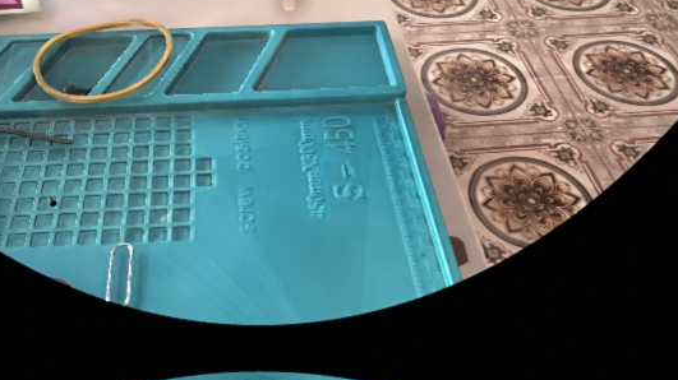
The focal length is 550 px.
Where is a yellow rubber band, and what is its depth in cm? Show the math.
Location: (38, 56)
Edges: (36, 76), (172, 48)
Apparent size = √((172 − 36)² + (76 − 48)²) = 139 px
True size ≈ 5.6 cm
Depth = focal length × true size ÷ apparent size = 550 × 5.6 ÷ 139 = 22.2 cm
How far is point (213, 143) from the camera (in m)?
0.212
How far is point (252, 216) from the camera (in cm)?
19.2
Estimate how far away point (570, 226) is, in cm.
1.6
